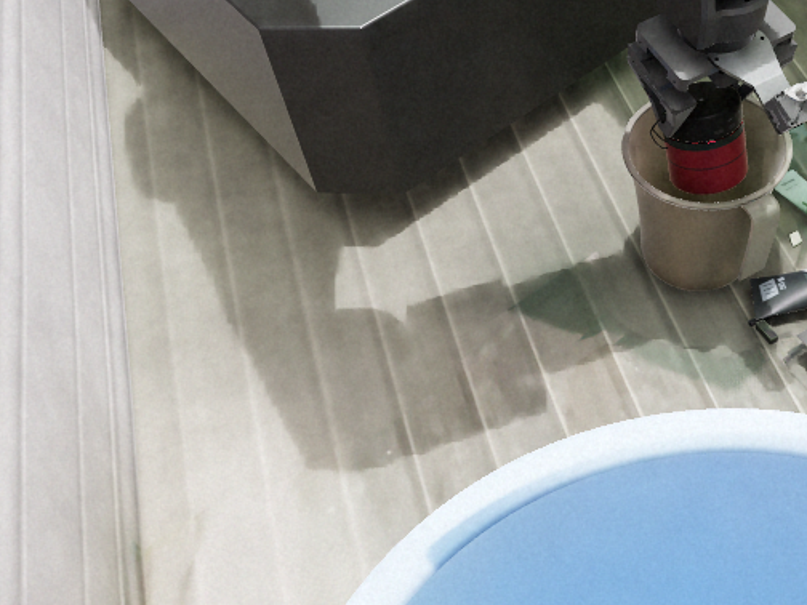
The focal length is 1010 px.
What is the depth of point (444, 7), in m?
0.870
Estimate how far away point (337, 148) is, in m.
0.942
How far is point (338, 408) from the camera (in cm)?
89.9
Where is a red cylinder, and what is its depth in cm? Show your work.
Pixel: (689, 172)
Edges: (667, 166), (746, 155)
Apparent size = sqrt((746 - 667)**2 + (166 - 155)**2) = 80 px
Real size ~ 6.5 cm
Depth = focal length * real size / apparent size = 1010 * 6.5 / 80 = 82.1 cm
